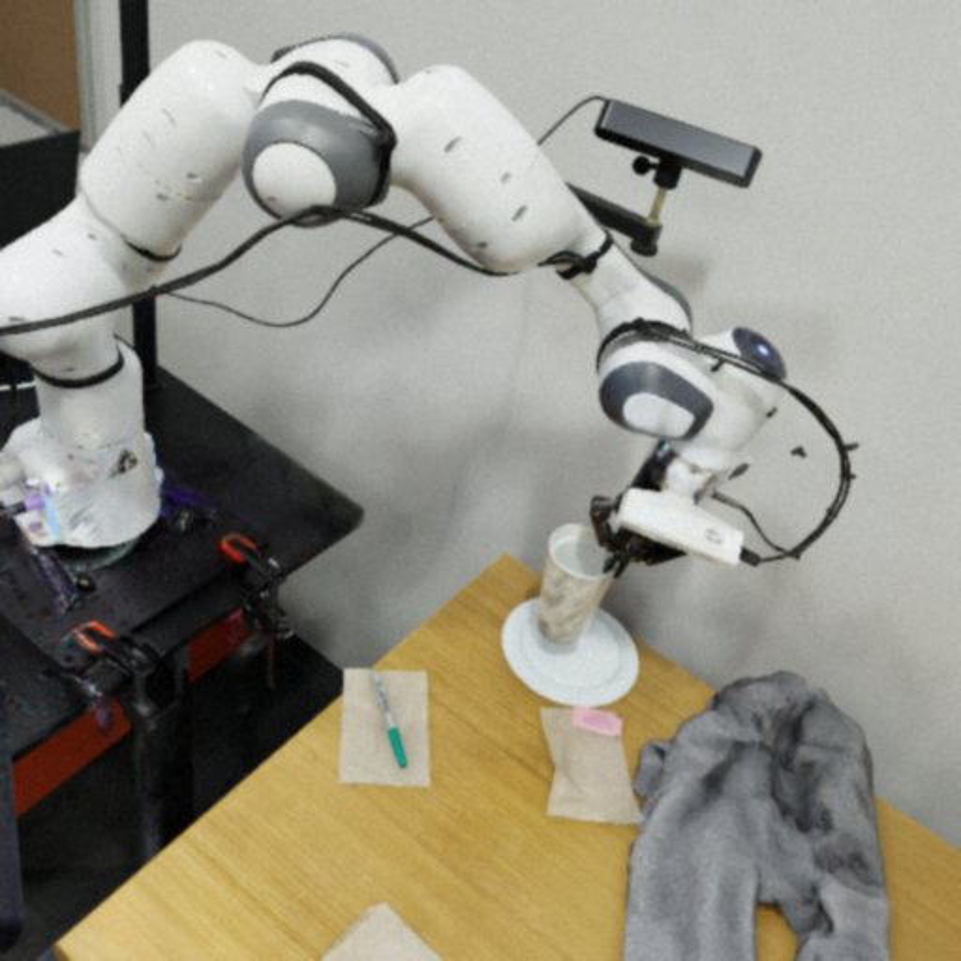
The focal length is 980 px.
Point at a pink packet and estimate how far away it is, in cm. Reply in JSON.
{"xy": [612, 727], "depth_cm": 123.3}
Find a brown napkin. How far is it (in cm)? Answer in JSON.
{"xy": [595, 781], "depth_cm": 117.0}
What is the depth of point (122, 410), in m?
1.081
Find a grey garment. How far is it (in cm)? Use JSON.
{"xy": [802, 800], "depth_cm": 119.3}
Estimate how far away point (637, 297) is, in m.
1.017
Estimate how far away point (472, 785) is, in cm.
113.6
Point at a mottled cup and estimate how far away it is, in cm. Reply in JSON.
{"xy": [565, 595], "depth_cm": 118.6}
